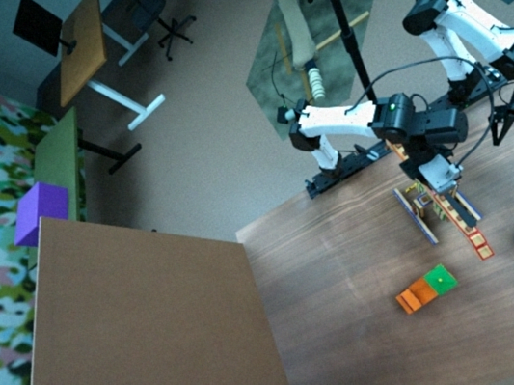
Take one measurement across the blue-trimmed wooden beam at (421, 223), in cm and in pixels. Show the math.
Physical size ≈ 22.3 cm
Edges: (394, 189), (437, 243)
Size in pixels = √((437 − 394)² + (243 − 189)²) = 69 px
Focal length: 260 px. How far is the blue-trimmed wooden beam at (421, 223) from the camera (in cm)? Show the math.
Depth = focal length × physical size / size in pixels = 260 × 22.3 / 69 = 84.0 cm
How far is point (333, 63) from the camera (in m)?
2.17
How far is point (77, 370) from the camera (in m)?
0.50
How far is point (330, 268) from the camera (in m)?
1.01
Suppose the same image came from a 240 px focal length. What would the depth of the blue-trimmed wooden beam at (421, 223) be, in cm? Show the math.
Depth = focal length × physical size / size in pixels = 240 × 22.3 / 69 = 77.6 cm
